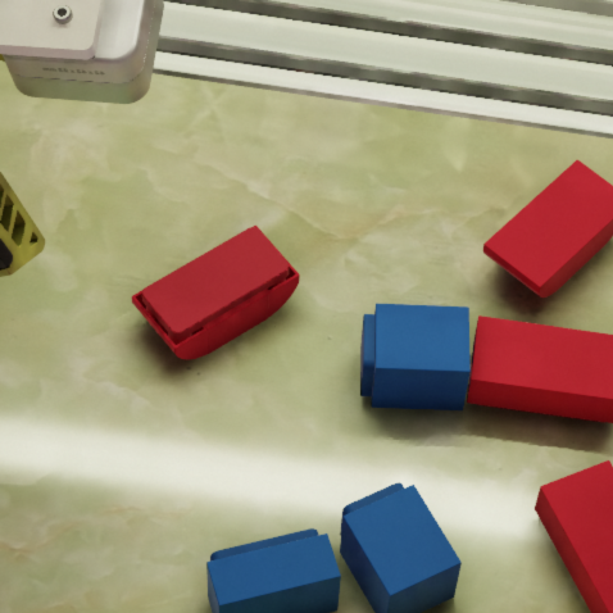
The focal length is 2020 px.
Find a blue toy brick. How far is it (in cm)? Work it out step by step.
Position in the image: (407, 532)
Edge pixels: (365, 497), (430, 609)
Span in pixels = sqrt((430 - 365)^2 + (609 - 497)^2) = 129 px
Physical span: about 5.2 cm
Depth = focal length * physical span / span in pixels = 2020 * 5.2 / 129 = 81.4 cm
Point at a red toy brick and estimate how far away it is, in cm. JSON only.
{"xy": [587, 527], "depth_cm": 80.1}
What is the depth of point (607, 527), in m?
0.80
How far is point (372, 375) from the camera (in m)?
0.83
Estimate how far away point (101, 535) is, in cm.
80.3
